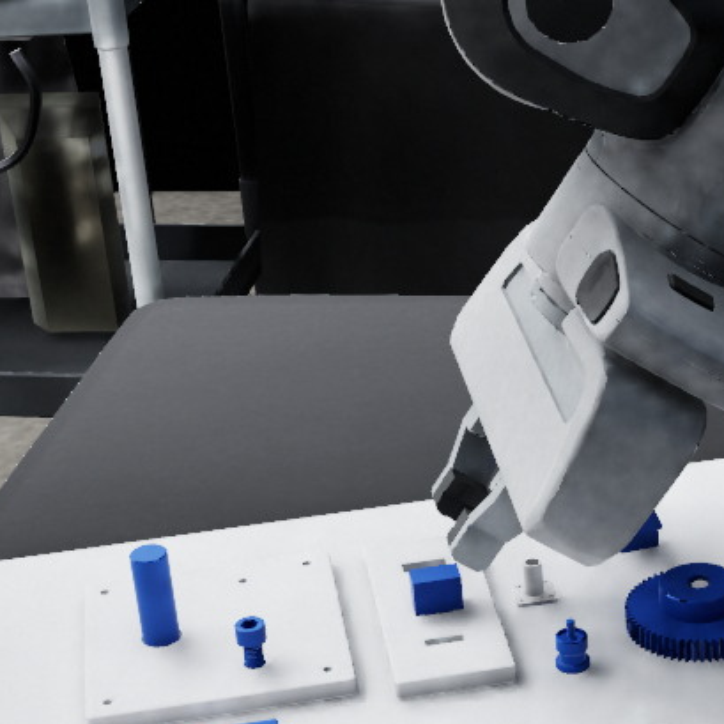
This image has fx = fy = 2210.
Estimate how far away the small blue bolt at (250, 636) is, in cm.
93.5
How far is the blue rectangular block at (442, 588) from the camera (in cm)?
95.3
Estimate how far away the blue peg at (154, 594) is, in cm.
96.3
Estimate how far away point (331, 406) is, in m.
1.17
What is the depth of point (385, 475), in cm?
109.2
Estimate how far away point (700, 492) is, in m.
1.04
